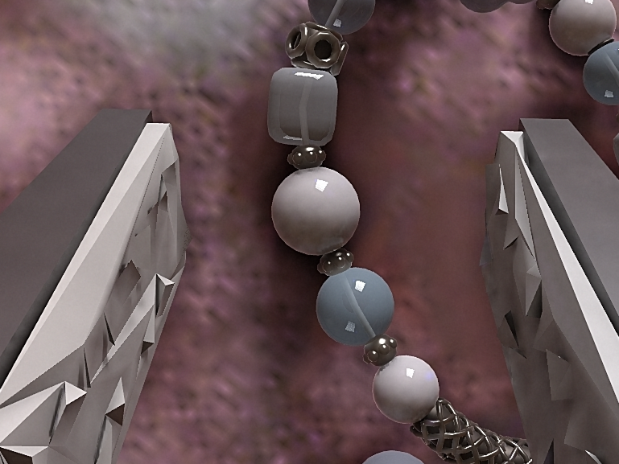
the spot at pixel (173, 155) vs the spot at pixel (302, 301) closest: The spot at pixel (173, 155)
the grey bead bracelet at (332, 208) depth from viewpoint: 8.0 cm
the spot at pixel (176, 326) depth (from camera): 9.0 cm
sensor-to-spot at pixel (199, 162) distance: 8.8 cm
